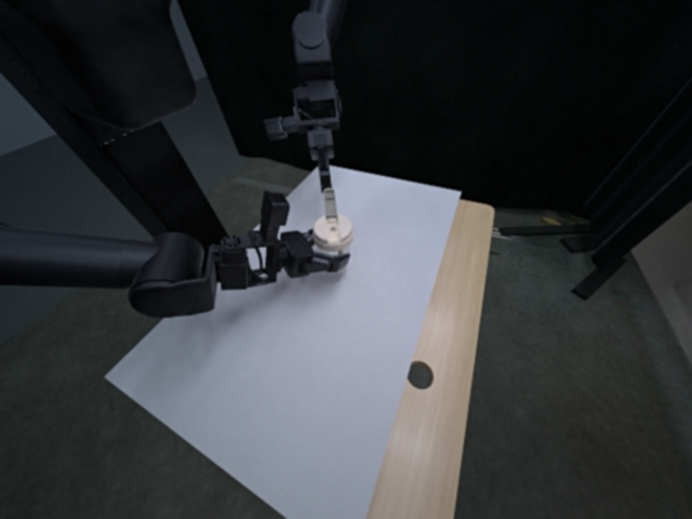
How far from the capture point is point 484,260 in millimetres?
599

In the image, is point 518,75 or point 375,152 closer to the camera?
point 518,75

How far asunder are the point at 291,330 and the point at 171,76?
1.633 feet

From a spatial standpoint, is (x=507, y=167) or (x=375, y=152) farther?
(x=375, y=152)

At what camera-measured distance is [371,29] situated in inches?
49.36

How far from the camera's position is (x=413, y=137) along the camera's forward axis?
62.14 inches

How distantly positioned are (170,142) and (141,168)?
98mm

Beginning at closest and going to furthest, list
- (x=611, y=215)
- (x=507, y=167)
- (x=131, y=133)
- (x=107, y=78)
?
(x=107, y=78) → (x=131, y=133) → (x=611, y=215) → (x=507, y=167)

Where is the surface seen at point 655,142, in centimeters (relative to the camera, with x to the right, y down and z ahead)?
(132.0, -50.0, 104.9)

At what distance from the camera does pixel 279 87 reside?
170.8 centimetres

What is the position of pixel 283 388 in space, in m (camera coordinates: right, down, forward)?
(-0.106, 0.221, 0.421)

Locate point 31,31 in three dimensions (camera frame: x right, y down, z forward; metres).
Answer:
(-0.402, -0.291, 0.315)

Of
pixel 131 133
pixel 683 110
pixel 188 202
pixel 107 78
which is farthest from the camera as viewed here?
pixel 683 110

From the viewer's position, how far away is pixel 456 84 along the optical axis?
50.33 inches

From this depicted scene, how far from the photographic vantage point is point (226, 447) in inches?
14.69

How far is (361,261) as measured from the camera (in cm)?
59.2

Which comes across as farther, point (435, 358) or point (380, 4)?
point (380, 4)

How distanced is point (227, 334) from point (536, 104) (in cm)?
165.6

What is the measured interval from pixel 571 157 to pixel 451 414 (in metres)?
1.677

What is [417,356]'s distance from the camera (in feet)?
1.517

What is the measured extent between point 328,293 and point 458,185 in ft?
4.887

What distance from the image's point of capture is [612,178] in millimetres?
1235

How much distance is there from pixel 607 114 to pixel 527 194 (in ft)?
1.599
